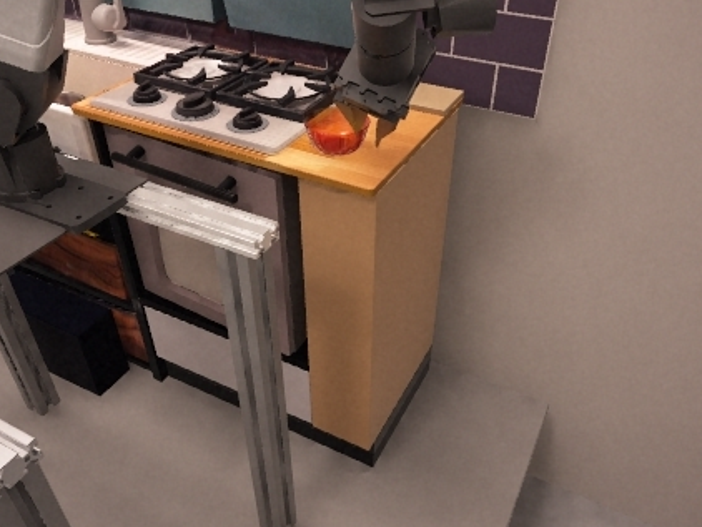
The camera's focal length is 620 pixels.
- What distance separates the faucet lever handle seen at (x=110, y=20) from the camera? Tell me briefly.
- Approximately 100cm.
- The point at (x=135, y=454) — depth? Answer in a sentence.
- The camera is 102cm from the point at (x=135, y=454).
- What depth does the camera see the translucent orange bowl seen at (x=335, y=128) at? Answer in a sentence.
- I'd estimate 76cm.
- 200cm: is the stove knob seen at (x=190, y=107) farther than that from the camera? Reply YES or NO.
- NO
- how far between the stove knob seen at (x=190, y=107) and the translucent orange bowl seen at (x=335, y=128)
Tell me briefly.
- Around 19cm, point to point.
